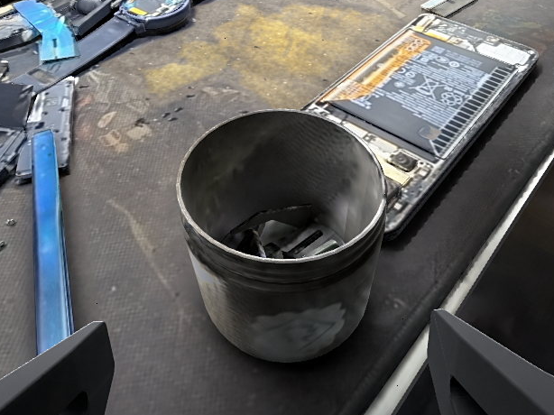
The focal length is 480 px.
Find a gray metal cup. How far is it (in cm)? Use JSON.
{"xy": [263, 161], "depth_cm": 16.5}
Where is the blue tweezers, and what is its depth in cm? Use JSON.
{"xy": [51, 304], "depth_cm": 15.6}
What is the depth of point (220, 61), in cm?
27.2
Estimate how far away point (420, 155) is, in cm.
20.8
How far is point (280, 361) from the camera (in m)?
0.148
